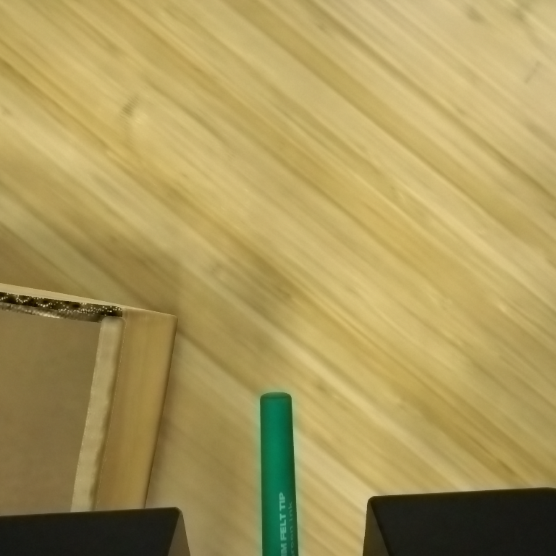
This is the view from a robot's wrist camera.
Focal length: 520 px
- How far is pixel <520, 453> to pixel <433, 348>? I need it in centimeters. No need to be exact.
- About 7 cm
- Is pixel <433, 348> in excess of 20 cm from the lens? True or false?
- True
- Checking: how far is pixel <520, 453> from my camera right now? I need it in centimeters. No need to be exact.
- About 28 cm
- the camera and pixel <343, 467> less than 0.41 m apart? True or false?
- True
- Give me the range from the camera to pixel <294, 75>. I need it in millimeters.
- About 287 mm
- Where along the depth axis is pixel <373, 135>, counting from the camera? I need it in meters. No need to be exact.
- About 0.29 m
